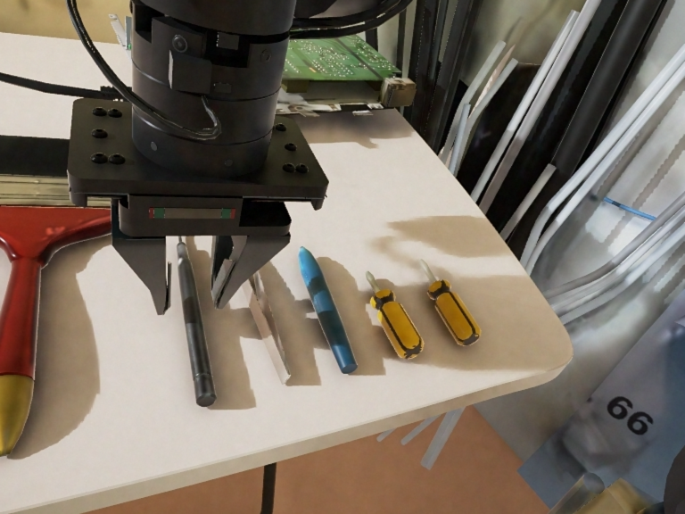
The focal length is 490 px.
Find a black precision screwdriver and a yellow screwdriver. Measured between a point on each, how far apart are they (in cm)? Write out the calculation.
Black precision screwdriver: pixel (184, 264), depth ≈ 30.2 cm
Yellow screwdriver: pixel (394, 330), depth ≈ 29.8 cm
Difference in the image plane ≈ 13.5 cm
Depth difference = 30.2 - 29.8 = 0.4 cm
Straight-line distance = sqrt(difference in the image plane^2 + depth difference^2) = sqrt(13.5^2 + 0.4^2) = 13.5 cm
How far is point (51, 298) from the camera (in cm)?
27.4
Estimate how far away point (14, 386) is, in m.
0.217
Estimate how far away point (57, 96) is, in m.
0.430
